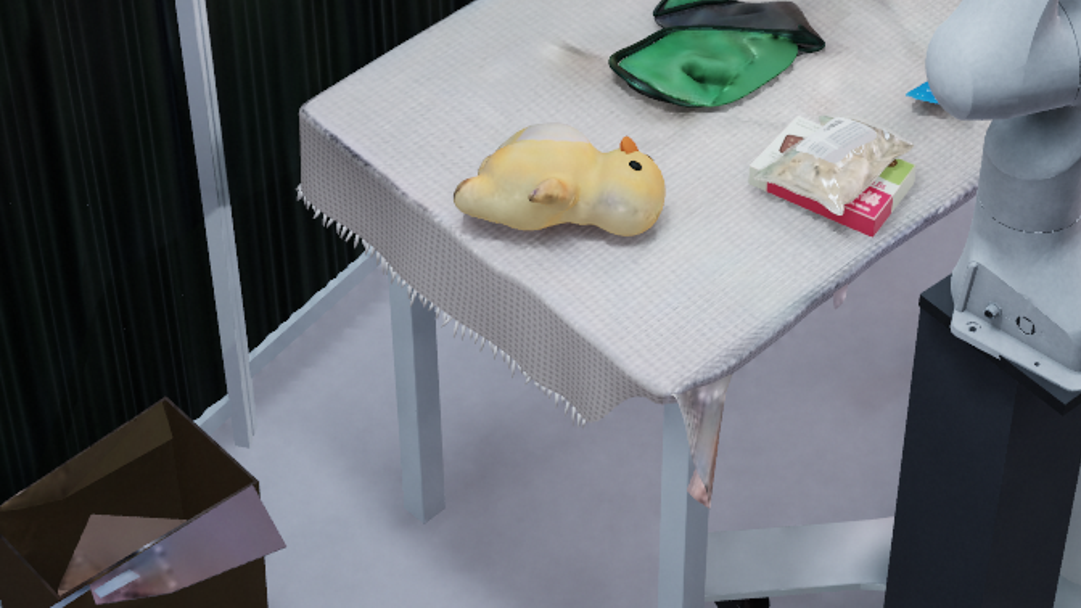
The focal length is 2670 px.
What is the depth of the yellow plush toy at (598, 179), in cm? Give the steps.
Physical size ≈ 19.8 cm
Opposite edges: (477, 172), (664, 183)
Size in the image = √((664 - 477)² + (183 - 172)²) = 187 px
Depth = focal length × physical size / size in the image = 2670 × 19.8 / 187 = 282.7 cm
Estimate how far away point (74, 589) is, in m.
3.055
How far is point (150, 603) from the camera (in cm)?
317.4
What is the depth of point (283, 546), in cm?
313.2
